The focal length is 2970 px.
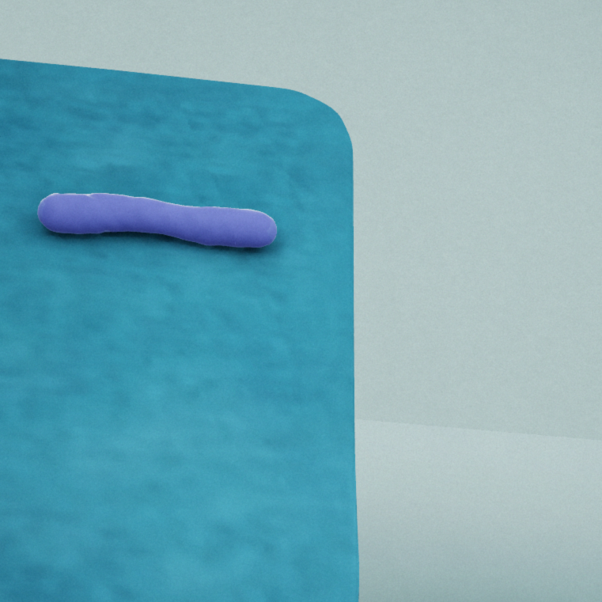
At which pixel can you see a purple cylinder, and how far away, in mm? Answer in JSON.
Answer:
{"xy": [83, 213], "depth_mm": 1242}

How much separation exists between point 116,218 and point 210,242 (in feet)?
0.133

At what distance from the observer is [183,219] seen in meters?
1.247

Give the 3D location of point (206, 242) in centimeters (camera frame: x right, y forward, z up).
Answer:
(-4.0, 125.1, 2.5)

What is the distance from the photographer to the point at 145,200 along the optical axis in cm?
125.1

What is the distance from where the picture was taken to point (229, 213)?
1.248 metres

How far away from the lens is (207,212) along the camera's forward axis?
4.094ft

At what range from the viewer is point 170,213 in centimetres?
124.7

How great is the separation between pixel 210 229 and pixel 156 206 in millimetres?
25

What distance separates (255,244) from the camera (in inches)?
49.23

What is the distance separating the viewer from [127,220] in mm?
1247

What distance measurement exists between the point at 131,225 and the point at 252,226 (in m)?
0.051

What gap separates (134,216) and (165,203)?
1.5 centimetres

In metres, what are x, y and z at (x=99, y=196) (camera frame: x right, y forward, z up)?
(-0.085, 1.248, 0.044)

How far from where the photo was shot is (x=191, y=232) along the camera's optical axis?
1.248 meters
